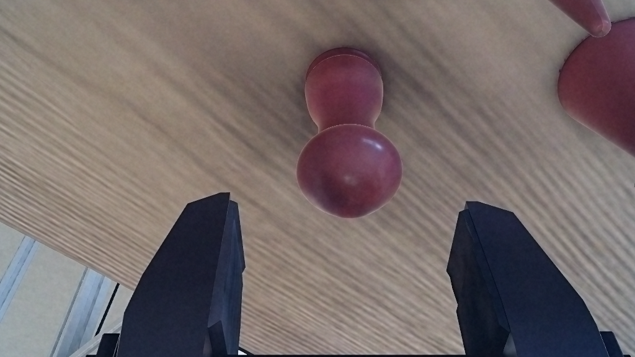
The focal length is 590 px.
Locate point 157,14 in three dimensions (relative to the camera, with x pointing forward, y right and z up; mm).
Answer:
(178, -48, 50)

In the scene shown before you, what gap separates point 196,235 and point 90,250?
0.14 meters

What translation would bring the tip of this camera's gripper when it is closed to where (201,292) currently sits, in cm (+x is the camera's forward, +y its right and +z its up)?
(-3.3, -2.8, -0.9)

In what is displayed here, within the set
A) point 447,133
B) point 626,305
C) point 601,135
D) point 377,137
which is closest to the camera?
point 377,137

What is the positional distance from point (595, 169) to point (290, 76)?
0.12m

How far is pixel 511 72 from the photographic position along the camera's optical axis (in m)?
0.19

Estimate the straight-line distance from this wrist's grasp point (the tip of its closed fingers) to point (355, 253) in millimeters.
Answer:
107

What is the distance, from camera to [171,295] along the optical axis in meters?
0.11

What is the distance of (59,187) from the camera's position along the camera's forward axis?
0.732 feet

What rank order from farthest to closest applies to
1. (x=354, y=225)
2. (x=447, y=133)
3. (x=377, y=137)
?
(x=354, y=225) > (x=447, y=133) > (x=377, y=137)

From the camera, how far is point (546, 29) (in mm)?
180

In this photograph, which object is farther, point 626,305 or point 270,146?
point 626,305

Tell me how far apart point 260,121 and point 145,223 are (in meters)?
0.07

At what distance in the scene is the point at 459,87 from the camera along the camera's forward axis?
194mm

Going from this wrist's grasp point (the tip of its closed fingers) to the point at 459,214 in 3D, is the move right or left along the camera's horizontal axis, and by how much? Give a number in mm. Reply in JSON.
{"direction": "right", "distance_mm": 25}

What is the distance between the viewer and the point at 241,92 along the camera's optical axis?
7.69 inches

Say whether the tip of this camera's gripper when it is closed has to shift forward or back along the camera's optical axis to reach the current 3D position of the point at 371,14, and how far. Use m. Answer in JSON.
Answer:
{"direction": "forward", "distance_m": 0.036}

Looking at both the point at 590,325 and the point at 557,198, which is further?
the point at 557,198

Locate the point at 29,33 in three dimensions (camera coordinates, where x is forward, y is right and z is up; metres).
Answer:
(0.182, -0.089, 0.045)

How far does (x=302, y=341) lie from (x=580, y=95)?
0.17 m

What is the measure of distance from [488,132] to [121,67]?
0.412 ft

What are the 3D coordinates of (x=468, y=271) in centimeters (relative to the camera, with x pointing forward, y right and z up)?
(12.5, 3.2, -2.0)

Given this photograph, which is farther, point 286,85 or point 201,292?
point 286,85

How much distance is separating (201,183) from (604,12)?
156 millimetres

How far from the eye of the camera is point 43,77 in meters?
0.19

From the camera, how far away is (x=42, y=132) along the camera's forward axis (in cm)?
20.7

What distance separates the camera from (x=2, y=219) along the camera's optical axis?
0.23 meters
